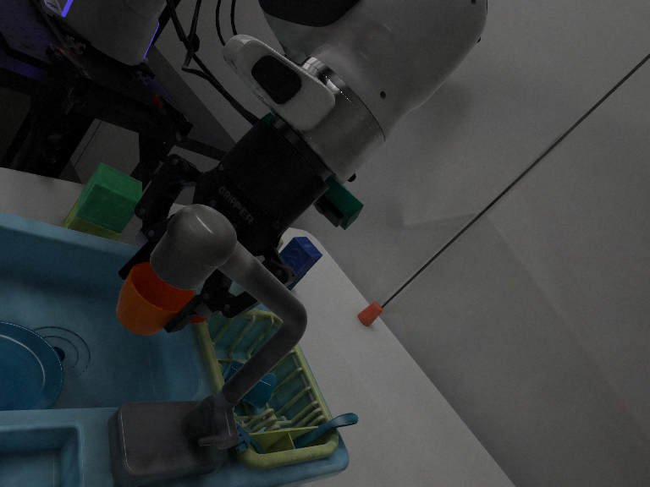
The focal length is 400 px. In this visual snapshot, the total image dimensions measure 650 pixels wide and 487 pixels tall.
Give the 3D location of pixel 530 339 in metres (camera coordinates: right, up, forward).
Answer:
(0.460, -0.215, 0.901)

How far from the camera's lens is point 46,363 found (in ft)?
1.092

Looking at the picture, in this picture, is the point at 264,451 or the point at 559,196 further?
the point at 559,196

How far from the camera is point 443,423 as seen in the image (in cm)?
87.6

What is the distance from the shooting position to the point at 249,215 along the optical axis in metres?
0.308

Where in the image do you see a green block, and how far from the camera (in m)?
[105,190], 0.473 m

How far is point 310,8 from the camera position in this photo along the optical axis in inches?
11.37

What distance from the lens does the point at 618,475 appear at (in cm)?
80.3

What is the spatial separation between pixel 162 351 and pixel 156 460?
16.1 cm

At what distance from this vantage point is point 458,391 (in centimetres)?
96.8

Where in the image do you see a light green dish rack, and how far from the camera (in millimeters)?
(281, 455), 358 millimeters

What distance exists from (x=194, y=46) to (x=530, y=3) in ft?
3.022

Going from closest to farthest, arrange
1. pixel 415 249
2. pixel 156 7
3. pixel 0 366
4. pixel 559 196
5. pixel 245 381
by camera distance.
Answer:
pixel 245 381
pixel 0 366
pixel 156 7
pixel 559 196
pixel 415 249

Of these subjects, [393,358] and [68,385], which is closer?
[68,385]

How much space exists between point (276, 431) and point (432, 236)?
0.753m

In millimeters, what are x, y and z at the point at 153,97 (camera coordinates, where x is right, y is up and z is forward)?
(-321, 273, 753)

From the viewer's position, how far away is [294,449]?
0.377 m

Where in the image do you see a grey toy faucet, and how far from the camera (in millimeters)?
(199, 441), 273 millimeters

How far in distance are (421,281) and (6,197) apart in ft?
2.796

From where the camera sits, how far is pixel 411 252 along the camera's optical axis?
105.4cm
